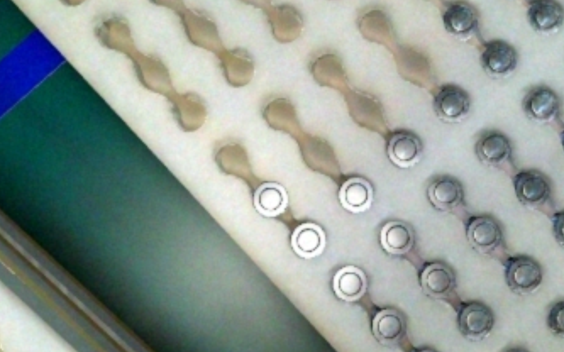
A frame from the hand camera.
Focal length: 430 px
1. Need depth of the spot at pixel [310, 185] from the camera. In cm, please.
14.9
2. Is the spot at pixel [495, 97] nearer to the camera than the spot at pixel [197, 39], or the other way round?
spot at pixel [495, 97]
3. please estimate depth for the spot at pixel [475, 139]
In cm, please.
13.8
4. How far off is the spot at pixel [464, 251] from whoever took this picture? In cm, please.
14.0
